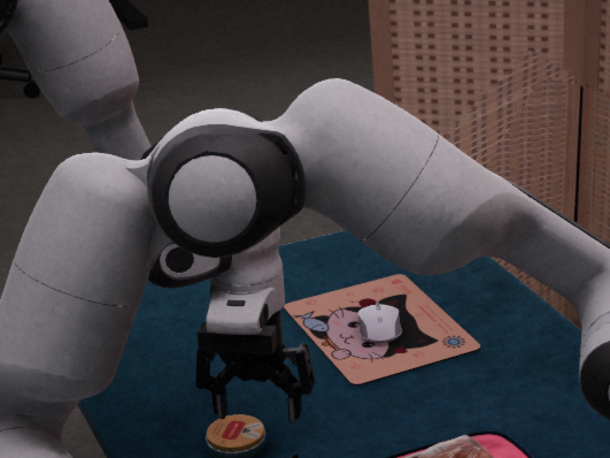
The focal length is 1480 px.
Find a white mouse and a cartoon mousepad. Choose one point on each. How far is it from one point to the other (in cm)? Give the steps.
White mouse: pixel (375, 325), depth: about 212.4 cm
Cartoon mousepad: pixel (331, 315), depth: about 220.0 cm
Gap across the image: about 6.6 cm
Depth gap = 220.0 - 212.4 = 7.6 cm
Total distance = sqrt(gap across the image^2 + depth gap^2) = sqrt(6.6^2 + 7.6^2) = 10.1 cm
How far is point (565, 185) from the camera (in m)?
2.52
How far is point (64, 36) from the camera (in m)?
1.54
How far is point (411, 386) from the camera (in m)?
2.04
